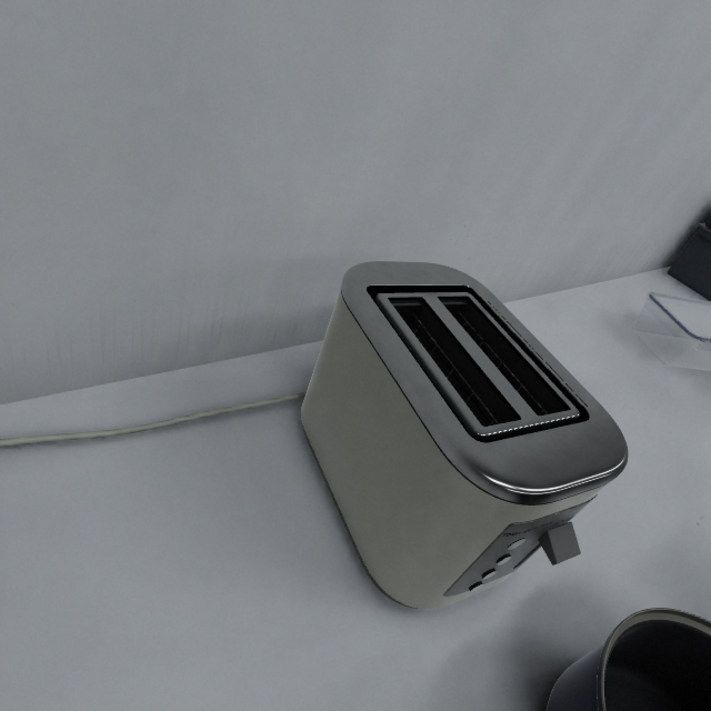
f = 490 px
closest to lens, the power cord at <41, 438> or the clear container at <672, 348>: the power cord
far object the spot at pixel <234, 252> vs the spot at pixel <424, 411>: the spot at pixel <234, 252>
the spot at pixel <299, 19> camera depth: 35 cm
the spot at pixel <541, 103> camera distance: 56 cm
the spot at pixel <181, 342> range from camera: 50 cm
the spot at pixel <446, 73> camera range: 46 cm
the spot at pixel <623, 452> distance to camera: 34 cm
